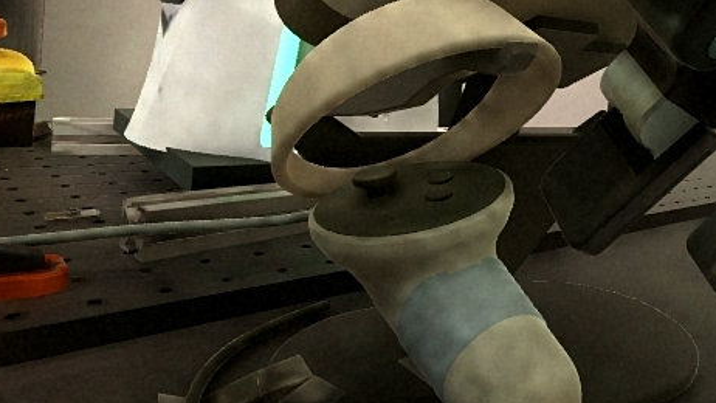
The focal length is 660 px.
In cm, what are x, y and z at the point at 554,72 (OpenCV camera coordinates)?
(6.4, -4.2, 20.6)

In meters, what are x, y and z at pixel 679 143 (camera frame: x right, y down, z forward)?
(0.061, -0.010, 0.116)

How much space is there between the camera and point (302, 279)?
0.332 m

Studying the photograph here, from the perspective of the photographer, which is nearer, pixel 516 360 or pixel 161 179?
pixel 516 360

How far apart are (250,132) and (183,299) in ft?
0.431

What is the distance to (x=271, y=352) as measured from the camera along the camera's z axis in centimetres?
28.9

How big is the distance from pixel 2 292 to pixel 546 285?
23.0cm

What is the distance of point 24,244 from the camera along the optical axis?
0.314m

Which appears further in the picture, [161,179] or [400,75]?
[161,179]

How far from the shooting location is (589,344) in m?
0.281

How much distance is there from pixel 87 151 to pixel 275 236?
21.8 cm

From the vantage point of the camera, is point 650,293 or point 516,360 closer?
point 516,360

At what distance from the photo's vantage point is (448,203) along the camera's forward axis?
0.207 metres

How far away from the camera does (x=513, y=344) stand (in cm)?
17.3

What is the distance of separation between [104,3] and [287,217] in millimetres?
809

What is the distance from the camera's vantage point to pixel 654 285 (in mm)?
372

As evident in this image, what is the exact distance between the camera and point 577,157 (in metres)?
0.136

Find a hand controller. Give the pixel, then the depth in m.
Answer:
[413, 270], 0.196 m
